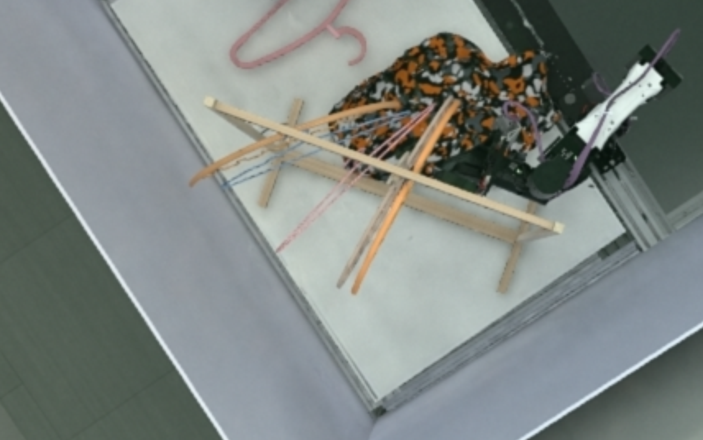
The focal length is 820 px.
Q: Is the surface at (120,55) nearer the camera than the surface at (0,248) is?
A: yes
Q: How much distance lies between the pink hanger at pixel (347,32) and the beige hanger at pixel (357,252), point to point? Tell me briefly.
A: Approximately 0.66 m.
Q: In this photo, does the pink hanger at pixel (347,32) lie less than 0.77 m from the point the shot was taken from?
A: no
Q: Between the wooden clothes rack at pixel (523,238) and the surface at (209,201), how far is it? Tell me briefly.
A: approx 0.66 m
